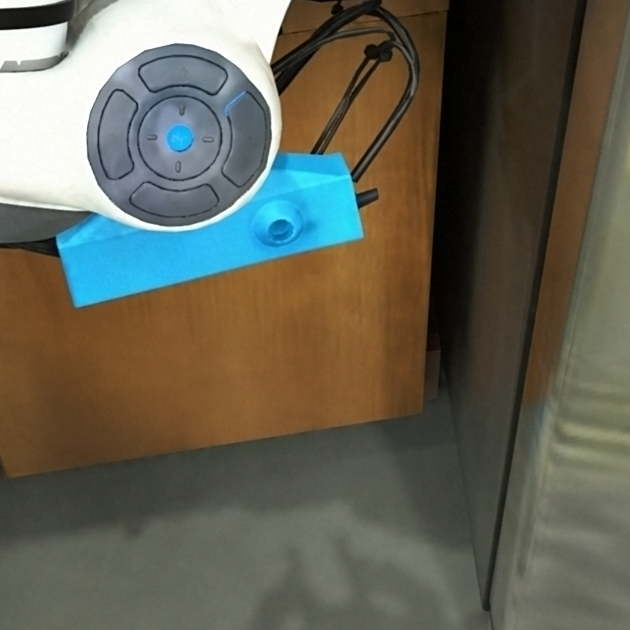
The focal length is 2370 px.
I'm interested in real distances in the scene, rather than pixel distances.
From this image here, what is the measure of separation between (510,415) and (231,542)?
1.518ft

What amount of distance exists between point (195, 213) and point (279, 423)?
3.344 ft

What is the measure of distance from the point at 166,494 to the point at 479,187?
0.516 m

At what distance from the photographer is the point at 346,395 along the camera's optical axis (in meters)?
1.857

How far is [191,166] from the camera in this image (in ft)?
2.839

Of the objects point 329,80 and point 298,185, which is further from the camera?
point 329,80

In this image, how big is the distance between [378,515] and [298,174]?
98.0 centimetres

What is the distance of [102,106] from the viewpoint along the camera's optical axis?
85.2 cm

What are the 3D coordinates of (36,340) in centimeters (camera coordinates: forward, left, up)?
(168.0, 19.7, -1.8)

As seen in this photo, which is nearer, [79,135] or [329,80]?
[79,135]

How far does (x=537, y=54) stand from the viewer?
127.7cm

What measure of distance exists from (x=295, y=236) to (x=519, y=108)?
0.352m

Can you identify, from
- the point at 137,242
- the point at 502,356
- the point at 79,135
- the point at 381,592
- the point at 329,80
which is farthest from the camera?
the point at 381,592

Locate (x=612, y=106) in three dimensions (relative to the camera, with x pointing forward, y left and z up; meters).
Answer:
(1.075, -0.135, 0.095)

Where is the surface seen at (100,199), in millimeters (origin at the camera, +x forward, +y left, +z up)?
(865, 78, 42)

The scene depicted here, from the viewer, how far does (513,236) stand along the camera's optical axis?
146.5 cm

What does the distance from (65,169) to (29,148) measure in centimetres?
1.6

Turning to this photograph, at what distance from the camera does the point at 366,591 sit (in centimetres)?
196.7

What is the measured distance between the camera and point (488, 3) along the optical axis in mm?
1458

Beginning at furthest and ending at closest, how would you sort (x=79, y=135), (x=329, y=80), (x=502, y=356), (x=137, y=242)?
(x=502, y=356) → (x=329, y=80) → (x=137, y=242) → (x=79, y=135)

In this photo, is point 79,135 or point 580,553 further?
point 580,553

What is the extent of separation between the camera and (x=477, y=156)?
1608 mm

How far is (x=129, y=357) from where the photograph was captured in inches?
68.12
